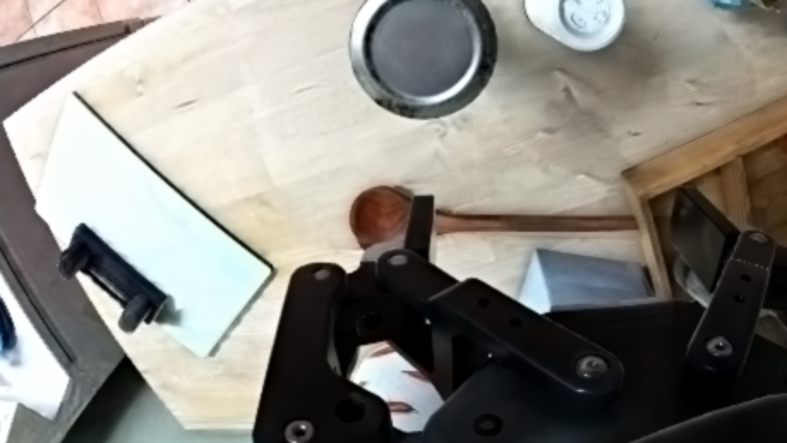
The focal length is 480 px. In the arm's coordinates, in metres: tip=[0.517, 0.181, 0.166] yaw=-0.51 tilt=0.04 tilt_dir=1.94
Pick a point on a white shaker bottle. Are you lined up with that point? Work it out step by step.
White shaker bottle: pixel (578, 4)
Going straight down, the gripper lands at: (504, 80)
Offset right in the image ≈ 0.036 m
Offset up in the image ≈ 0.068 m
Image right, in the arm's axes = (cos(yaw), sin(yaw)) = (cos(-0.51), sin(-0.51)) = (0.873, -0.488)
Image up, in the arm's axes = (-sin(yaw), cos(yaw)) = (0.488, 0.873)
Move = offset right × image right + offset up × image up = 0.036 × (0.873, -0.488) + 0.068 × (0.488, 0.873) = (0.065, 0.042) m
Target = tip + move = (0.517, 0.181) + (0.065, 0.042) = (0.582, 0.223) m
Distance to move = √(0.065² + 0.042²) = 0.077 m
Lined up (within 0.02 m)? 0.077 ≥ 0.02, so no
